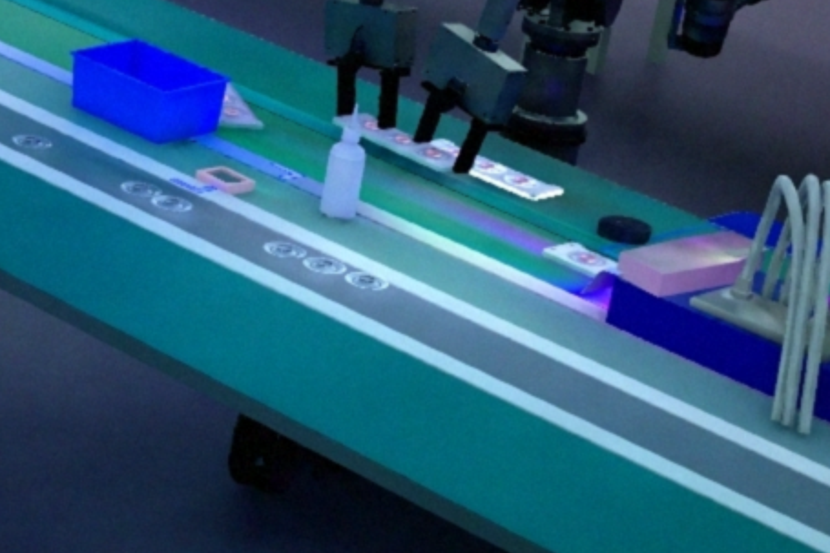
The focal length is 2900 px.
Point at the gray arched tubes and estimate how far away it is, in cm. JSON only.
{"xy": [814, 205], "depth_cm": 337.6}
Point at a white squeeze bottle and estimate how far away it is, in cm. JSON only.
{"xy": [349, 172], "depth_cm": 382.1}
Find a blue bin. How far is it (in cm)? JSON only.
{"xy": [152, 86], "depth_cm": 400.9}
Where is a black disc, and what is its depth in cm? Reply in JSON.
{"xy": [639, 234], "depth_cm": 393.8}
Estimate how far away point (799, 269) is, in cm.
336.7
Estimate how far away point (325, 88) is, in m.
4.42
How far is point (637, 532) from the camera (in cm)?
303.9
